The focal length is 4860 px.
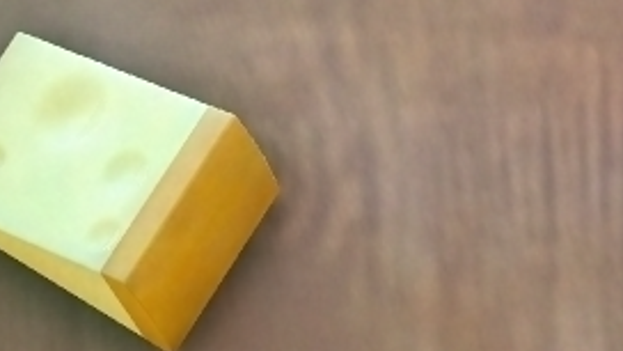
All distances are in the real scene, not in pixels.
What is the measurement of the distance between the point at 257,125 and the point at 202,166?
3.8cm

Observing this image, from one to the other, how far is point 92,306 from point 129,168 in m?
0.031

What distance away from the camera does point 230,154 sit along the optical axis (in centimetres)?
86.7

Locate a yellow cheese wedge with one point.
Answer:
(179, 182)

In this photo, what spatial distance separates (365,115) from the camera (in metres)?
0.898

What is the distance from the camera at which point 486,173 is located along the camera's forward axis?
89.5cm

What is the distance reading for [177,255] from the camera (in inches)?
34.06

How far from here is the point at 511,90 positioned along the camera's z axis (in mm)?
900

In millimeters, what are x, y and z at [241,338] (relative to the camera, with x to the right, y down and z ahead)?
(-13, 30, 886)

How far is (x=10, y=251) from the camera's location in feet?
2.906

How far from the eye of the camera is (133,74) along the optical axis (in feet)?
2.950

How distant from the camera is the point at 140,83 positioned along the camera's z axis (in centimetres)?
87.8

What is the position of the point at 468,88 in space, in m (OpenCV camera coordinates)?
(0.029, -0.016, 0.900)

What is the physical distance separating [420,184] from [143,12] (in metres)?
0.061
